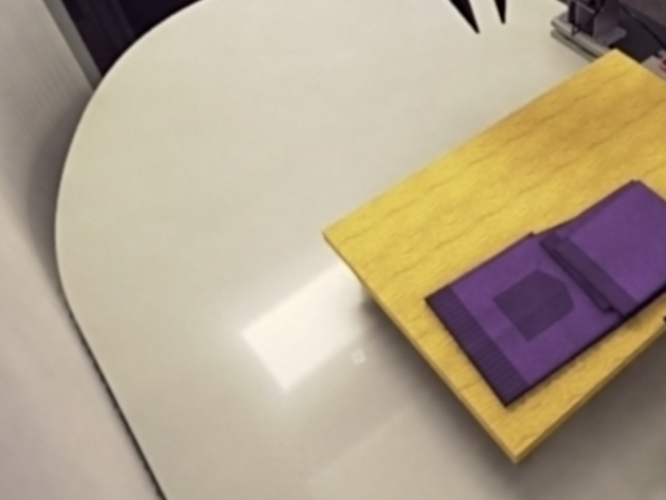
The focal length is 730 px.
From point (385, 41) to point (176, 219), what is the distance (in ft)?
1.576

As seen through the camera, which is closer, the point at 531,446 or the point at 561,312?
the point at 531,446

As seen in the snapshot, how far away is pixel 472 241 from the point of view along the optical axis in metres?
0.871

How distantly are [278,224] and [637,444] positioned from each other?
56.0 centimetres

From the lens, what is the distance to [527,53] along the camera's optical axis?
1.202m

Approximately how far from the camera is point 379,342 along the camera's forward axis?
938 mm

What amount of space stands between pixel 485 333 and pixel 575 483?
0.187 m

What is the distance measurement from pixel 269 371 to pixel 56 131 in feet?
2.038

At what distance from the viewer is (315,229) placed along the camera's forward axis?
1.063 metres

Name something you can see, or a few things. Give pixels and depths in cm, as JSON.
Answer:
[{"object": "board", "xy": [579, 128], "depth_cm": 94.4}, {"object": "trousers", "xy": [595, 280], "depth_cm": 78.6}]

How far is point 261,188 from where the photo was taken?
3.700ft

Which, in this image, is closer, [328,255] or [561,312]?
[561,312]

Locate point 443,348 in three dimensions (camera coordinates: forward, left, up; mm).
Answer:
(799, -123, -104)

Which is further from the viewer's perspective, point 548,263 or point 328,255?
point 328,255

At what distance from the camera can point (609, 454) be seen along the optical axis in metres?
0.797

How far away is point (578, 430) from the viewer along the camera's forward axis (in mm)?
819

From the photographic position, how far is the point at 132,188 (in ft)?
3.859

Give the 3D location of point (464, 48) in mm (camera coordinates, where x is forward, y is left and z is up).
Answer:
(1237, -234, 356)
